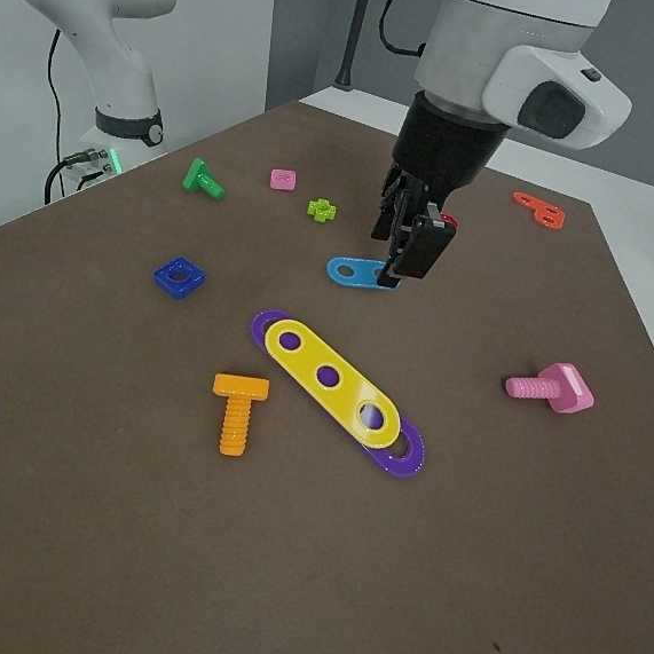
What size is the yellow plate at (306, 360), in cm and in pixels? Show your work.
Real size ≈ 15.5 cm
Edge pixels: (275, 323), (394, 440)
Size in pixels = √((394 - 275)² + (440 - 323)²) = 167 px
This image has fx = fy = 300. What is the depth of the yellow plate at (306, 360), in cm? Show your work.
Distance from the camera = focal length × real size / size in pixels = 300 × 15.5 / 167 = 27.8 cm
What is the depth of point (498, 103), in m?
0.18
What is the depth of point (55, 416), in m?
0.24
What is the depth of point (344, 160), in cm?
64.0
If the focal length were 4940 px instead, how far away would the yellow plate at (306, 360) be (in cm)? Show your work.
Distance from the camera = focal length × real size / size in pixels = 4940 × 15.5 / 167 = 458.5 cm
